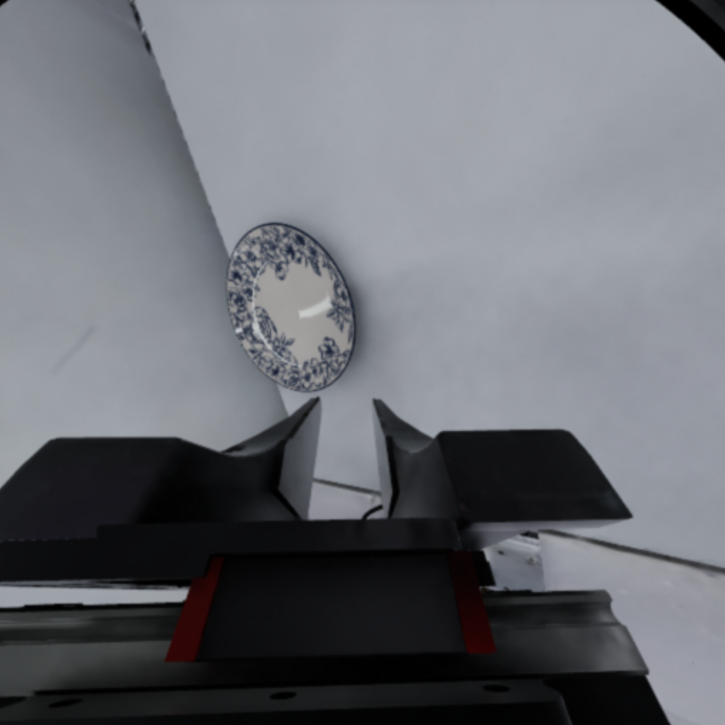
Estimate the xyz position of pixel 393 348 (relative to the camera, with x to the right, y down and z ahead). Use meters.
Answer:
(0.036, -0.017, 0.294)

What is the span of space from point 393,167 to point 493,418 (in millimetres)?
273

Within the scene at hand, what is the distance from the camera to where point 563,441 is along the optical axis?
0.037m

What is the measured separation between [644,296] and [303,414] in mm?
258

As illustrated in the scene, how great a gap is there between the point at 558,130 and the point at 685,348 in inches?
7.28

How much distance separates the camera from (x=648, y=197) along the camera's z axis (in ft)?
0.540

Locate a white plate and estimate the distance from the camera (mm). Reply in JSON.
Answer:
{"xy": [310, 298], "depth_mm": 310}

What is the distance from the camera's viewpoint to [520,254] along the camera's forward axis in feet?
0.679

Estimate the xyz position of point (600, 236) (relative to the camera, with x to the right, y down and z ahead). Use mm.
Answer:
(177, -95, 182)

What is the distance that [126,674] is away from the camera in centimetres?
2.5

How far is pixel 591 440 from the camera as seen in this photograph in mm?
231

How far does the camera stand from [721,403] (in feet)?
0.600

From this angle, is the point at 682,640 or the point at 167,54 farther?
the point at 167,54

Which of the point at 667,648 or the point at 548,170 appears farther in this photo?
the point at 667,648

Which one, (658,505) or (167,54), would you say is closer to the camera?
(658,505)

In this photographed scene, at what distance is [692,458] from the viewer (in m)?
0.202

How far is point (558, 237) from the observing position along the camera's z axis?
0.631ft

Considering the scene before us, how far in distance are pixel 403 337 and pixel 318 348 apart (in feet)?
0.391
